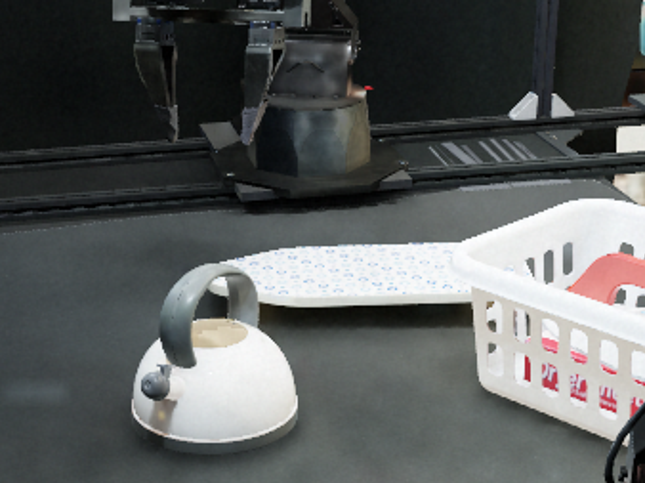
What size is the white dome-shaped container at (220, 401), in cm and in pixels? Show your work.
True span ≈ 13.6 cm
Edge pixels: (214, 263), (214, 453)
Apparent span = 453 − 263 = 190 px
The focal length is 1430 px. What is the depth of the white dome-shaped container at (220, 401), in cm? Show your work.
Distance from the camera = focal length × true span / apparent span = 1430 × 13.6 / 190 = 102.4 cm
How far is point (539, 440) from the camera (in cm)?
103.1
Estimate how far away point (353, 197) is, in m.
1.537
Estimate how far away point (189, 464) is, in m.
1.011
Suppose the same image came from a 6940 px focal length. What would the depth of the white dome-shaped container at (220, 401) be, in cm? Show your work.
Distance from the camera = focal length × true span / apparent span = 6940 × 13.6 / 190 = 496.8 cm
